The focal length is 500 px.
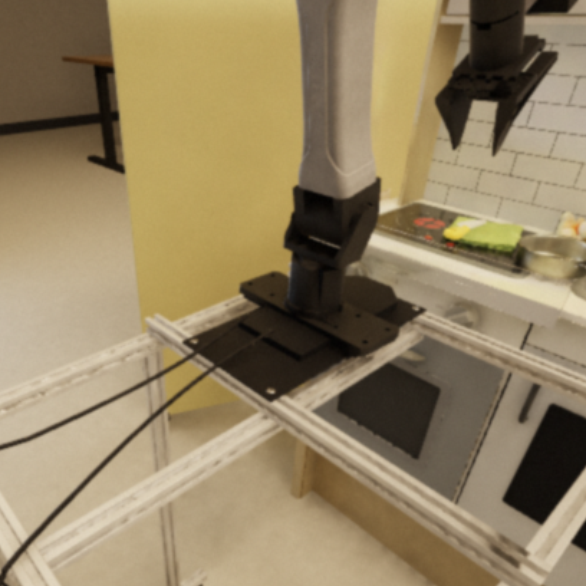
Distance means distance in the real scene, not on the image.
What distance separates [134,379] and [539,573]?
4.548 feet

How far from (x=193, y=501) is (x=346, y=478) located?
373 mm

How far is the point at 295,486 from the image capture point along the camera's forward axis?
1161 mm

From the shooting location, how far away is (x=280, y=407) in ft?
1.507

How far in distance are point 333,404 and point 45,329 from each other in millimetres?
1285

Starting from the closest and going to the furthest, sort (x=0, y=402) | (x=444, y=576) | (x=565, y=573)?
1. (x=0, y=402)
2. (x=565, y=573)
3. (x=444, y=576)

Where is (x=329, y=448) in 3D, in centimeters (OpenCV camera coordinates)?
(3.0, 14.2, 43.4)

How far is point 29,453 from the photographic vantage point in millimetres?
1202

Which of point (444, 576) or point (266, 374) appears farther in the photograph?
point (444, 576)

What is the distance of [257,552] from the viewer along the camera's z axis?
102.2 cm

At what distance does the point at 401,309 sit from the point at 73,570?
2.838ft

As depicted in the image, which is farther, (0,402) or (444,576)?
(444,576)

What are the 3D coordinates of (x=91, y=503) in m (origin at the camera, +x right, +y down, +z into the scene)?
(-0.491, 0.515, 1.081)

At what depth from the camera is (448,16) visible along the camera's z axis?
88.1 cm

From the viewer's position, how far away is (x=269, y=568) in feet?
3.253

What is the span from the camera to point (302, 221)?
569 millimetres

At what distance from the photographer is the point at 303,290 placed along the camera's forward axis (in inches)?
22.35
